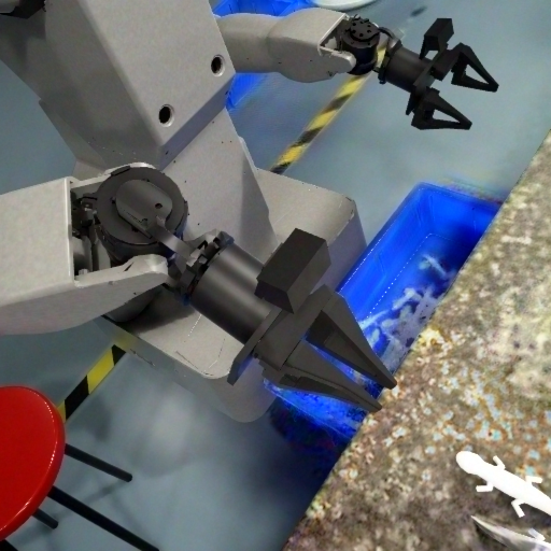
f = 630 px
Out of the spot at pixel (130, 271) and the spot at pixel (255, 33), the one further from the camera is the spot at pixel (255, 33).
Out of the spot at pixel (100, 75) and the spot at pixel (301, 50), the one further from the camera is the spot at pixel (301, 50).
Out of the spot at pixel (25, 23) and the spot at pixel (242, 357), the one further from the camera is the spot at pixel (25, 23).
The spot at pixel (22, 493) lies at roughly 0.930 metres from the camera.
